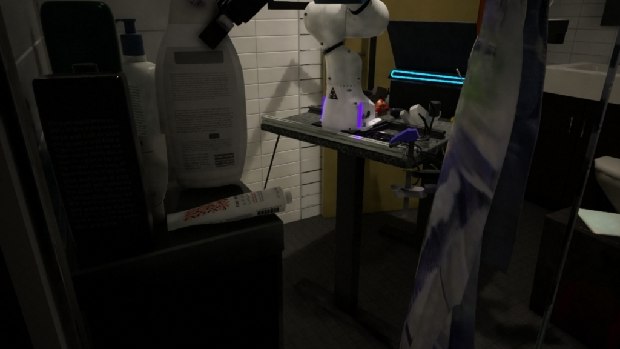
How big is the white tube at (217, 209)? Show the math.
Actual size ≈ 13.7 cm
Opposite edges: (167, 219), (292, 196)
Apparent size = sqrt((292 - 167)^2 + (219 - 196)^2) = 127 px
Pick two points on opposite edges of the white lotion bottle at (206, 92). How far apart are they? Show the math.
Actual size ≈ 10.3 cm
Opposite edges: (156, 96), (245, 89)
Apparent size = sqrt((245 - 156)^2 + (96 - 89)^2) = 89 px
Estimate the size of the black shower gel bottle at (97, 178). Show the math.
Actual size ≈ 16.6 cm
Opposite edges: (77, 72), (112, 253)
Apparent size = sqrt((112 - 77)^2 + (253 - 72)^2) = 184 px
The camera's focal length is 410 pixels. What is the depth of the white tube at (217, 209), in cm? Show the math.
Depth = focal length * actual size / apparent size = 410 * 13.7 / 127 = 44.2 cm
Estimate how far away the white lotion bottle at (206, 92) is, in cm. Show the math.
Depth = focal length * actual size / apparent size = 410 * 10.3 / 89 = 47.4 cm
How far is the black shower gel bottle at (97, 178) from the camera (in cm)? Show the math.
Depth = focal length * actual size / apparent size = 410 * 16.6 / 184 = 37.0 cm
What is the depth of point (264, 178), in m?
2.21
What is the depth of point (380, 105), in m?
1.57
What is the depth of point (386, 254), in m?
2.08
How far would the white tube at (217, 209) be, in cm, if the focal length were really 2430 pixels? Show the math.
Depth = focal length * actual size / apparent size = 2430 * 13.7 / 127 = 262.1 cm
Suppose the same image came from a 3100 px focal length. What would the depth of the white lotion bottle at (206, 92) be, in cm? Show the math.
Depth = focal length * actual size / apparent size = 3100 * 10.3 / 89 = 358.8 cm
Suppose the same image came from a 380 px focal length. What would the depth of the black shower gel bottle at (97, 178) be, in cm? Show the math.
Depth = focal length * actual size / apparent size = 380 * 16.6 / 184 = 34.3 cm
